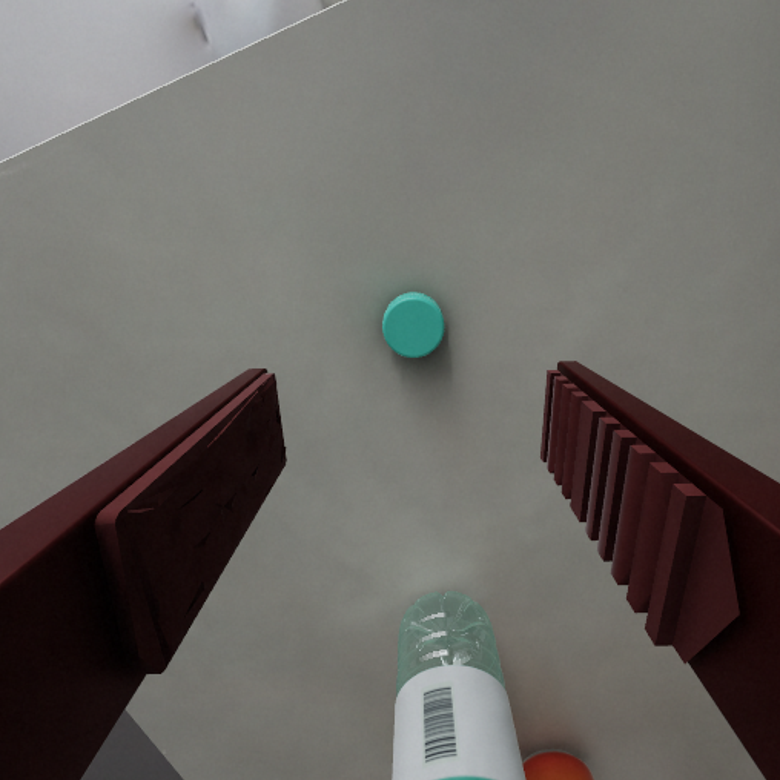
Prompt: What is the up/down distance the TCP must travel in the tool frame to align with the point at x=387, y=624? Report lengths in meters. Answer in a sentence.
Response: In the gripper's frame, the point at x=387, y=624 sits relative to its pointing line, up or down, at 0.221 m down.

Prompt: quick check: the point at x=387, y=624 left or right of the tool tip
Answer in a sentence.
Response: The point at x=387, y=624 is positioned to the gripper's left.

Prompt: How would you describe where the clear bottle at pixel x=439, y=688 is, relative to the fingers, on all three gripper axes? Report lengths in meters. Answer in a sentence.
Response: Along the gripper's own axes, the clear bottle at pixel x=439, y=688 is offset from the fingertips by 0.014 m right, 0.185 m down and 0.065 m forward.

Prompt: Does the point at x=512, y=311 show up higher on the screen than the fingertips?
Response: Yes.

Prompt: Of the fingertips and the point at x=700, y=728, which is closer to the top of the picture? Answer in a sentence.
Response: The fingertips are closer to the top edge than the point at x=700, y=728.

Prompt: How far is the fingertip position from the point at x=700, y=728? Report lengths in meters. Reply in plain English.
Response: Straight-line range from the fingertips to the point at x=700, y=728: 0.419 m.

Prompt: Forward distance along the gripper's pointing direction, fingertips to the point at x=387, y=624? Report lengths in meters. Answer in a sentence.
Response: Moving straight along its axis, the tool tip reaches the level of the point at x=387, y=624 after 0.128 m.

